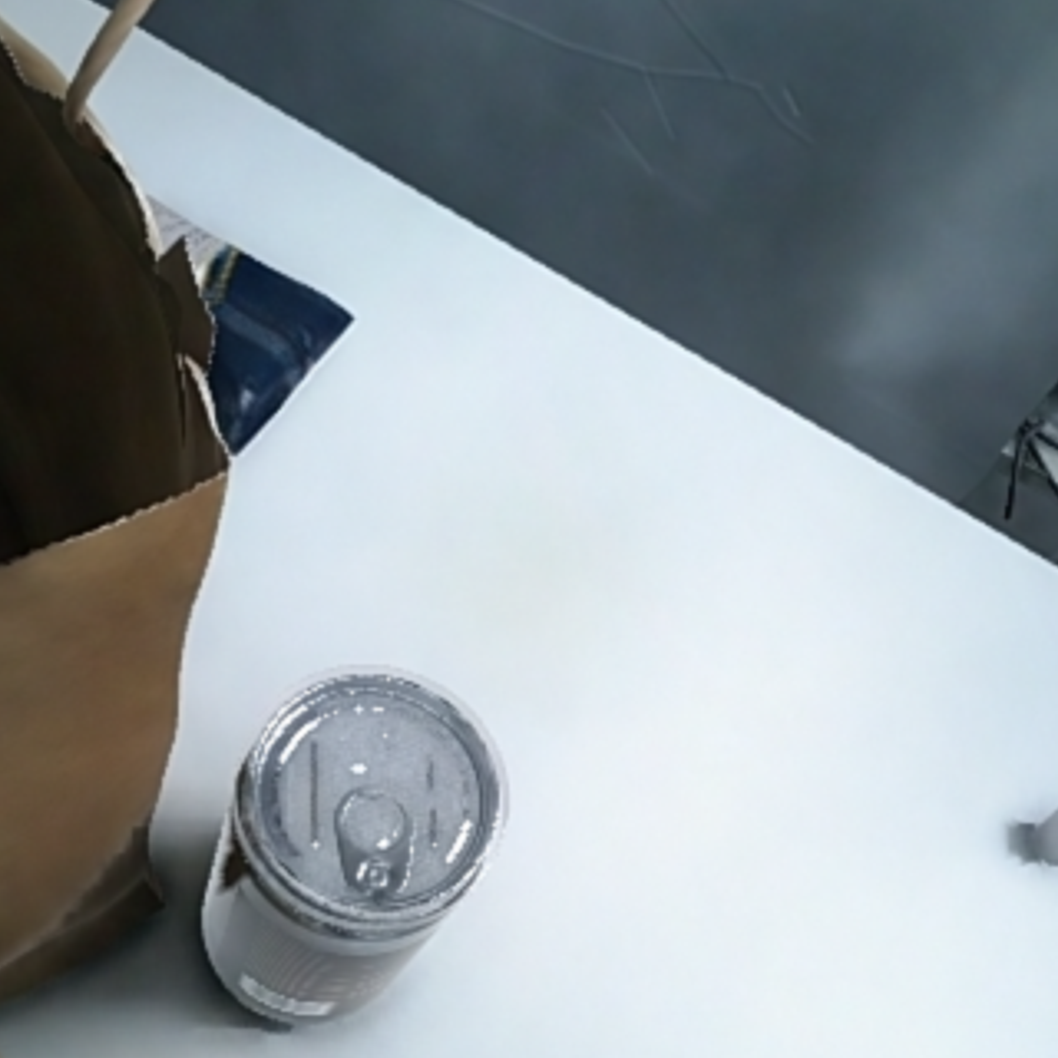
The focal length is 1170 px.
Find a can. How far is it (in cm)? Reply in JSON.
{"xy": [371, 772], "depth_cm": 30.7}
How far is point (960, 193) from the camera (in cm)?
75.6
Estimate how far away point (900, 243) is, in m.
0.79
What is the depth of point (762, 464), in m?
0.59
